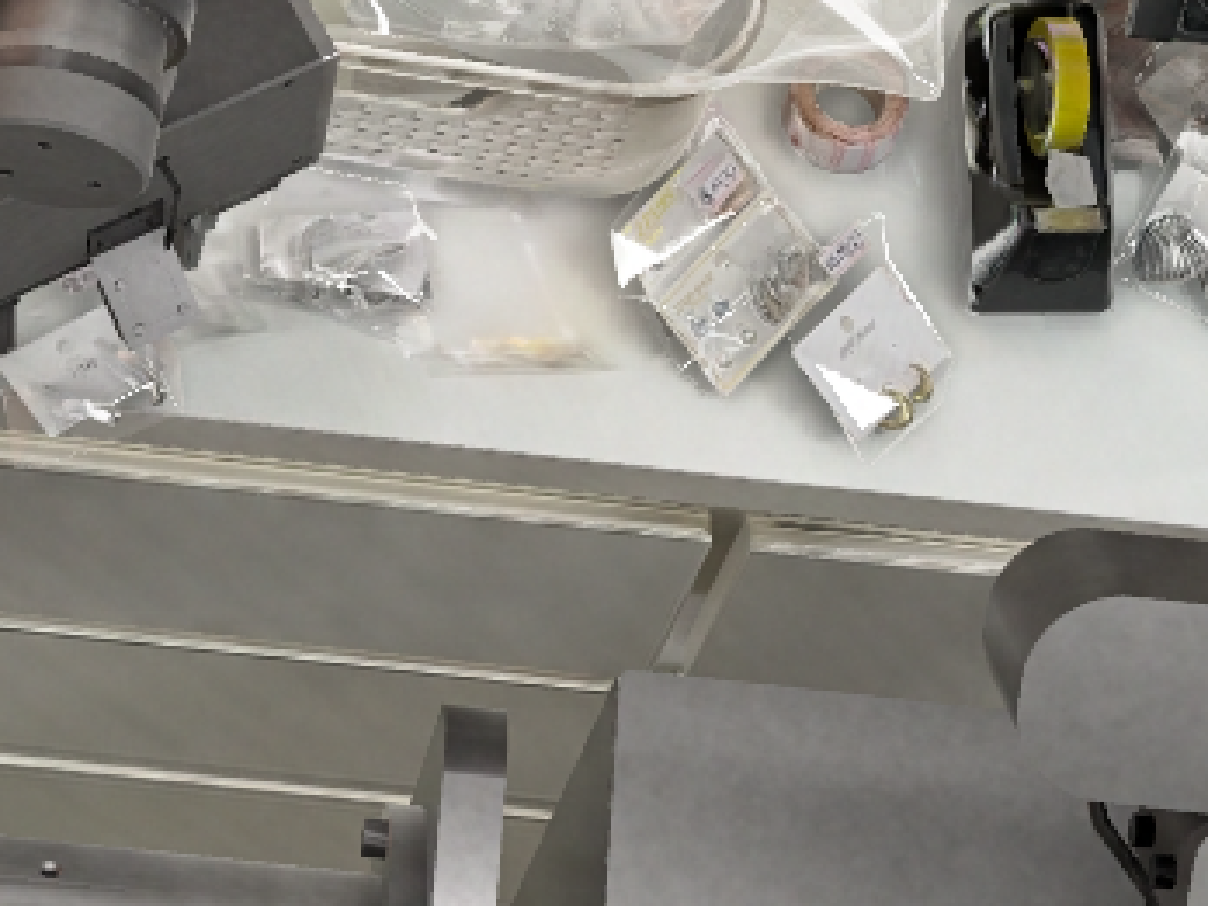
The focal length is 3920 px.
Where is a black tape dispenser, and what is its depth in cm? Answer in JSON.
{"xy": [1025, 81], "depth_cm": 145.3}
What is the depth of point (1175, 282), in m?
1.464
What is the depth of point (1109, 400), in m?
1.454
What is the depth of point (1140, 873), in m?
0.794
